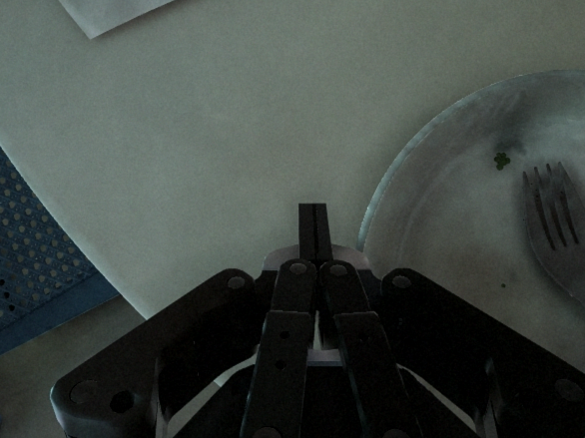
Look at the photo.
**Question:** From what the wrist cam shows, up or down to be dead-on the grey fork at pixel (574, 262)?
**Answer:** Camera frame says down.

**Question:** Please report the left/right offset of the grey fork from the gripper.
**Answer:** 116 millimeters right.

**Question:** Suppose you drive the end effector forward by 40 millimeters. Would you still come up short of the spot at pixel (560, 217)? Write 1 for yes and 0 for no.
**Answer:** 0

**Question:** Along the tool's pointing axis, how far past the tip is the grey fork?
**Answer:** 6 millimeters.

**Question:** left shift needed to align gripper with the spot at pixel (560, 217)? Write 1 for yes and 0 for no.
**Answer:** 0

